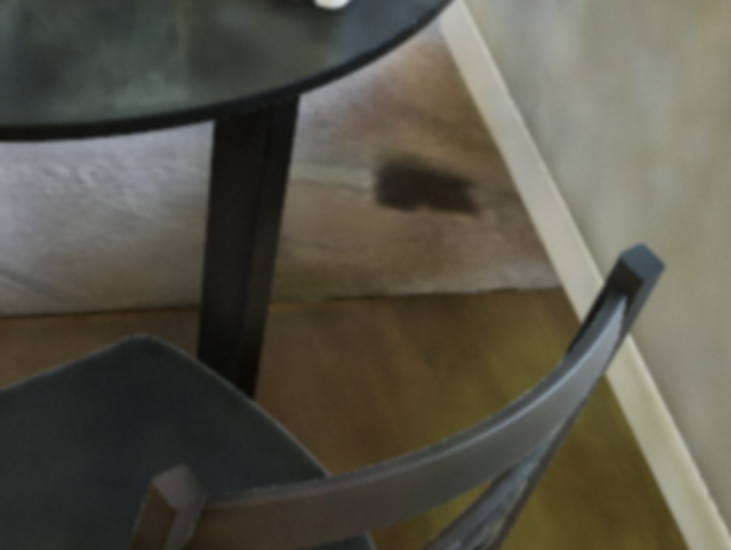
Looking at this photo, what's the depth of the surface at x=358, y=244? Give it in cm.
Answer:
about 327 cm
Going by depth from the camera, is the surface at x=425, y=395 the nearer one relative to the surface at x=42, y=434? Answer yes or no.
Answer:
no
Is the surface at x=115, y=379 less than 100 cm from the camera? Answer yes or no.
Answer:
no
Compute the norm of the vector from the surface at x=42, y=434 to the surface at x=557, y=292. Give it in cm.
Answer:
about 118 cm
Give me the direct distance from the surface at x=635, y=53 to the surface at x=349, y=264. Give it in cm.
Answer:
about 48 cm
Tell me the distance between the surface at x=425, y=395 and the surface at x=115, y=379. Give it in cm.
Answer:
about 84 cm
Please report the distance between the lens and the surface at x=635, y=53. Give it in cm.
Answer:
about 300 cm
